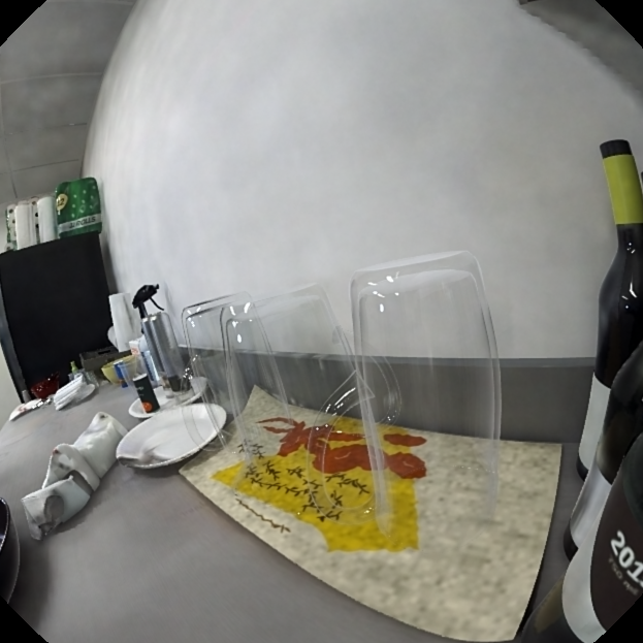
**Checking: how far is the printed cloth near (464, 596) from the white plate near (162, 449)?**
I get 480mm.

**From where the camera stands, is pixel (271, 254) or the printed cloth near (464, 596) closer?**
I'd say the printed cloth near (464, 596).

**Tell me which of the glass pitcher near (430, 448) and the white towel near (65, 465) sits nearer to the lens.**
Going with the glass pitcher.

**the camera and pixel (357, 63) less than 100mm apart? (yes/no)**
no

